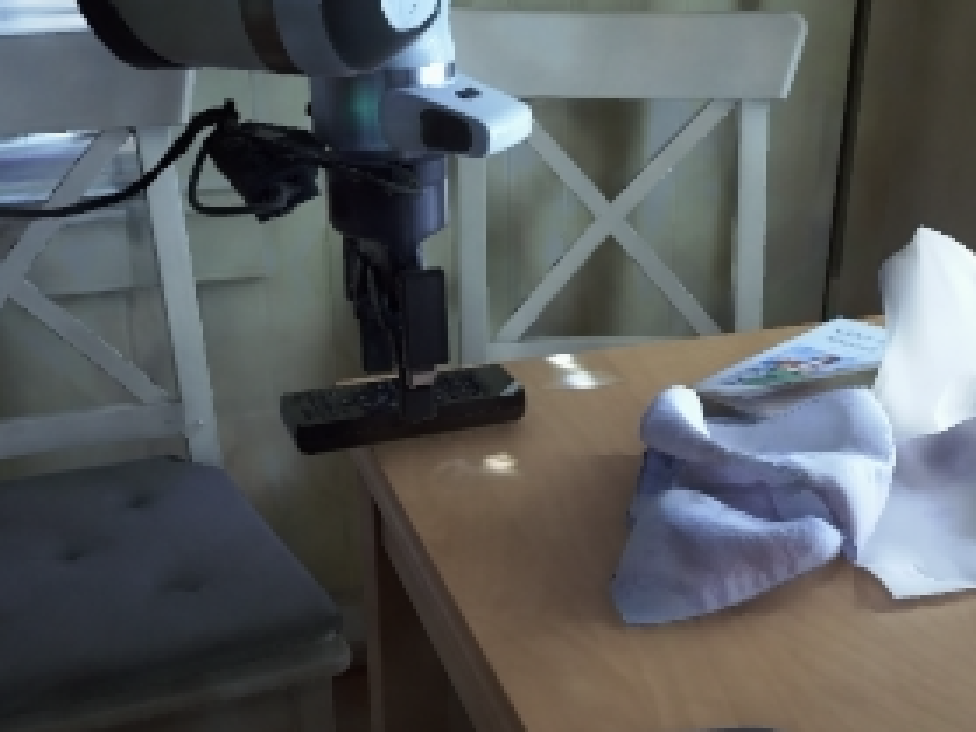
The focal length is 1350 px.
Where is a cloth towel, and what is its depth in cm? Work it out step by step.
Pixel: (834, 478)
Endpoints: (629, 506), (885, 506)
Size in the image = 885 − 629 = 256 px
Physical size ≈ 15.0 cm
Depth = focal length × physical size / size in the image = 1350 × 15.0 / 256 = 79.1 cm
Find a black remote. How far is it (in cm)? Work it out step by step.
Pixel: (470, 401)
Endpoints: (283, 426), (524, 392)
Size in the image = √((524 − 283)² + (426 − 392)²) = 243 px
Physical size ≈ 16.2 cm
Depth = focal length × physical size / size in the image = 1350 × 16.2 / 243 = 90.0 cm
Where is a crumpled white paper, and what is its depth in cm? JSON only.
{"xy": [942, 380], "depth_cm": 91.8}
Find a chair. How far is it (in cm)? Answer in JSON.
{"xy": [736, 43], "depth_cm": 154.4}
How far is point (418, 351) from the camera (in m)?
0.820
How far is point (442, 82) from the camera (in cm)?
79.5
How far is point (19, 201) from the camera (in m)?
1.519
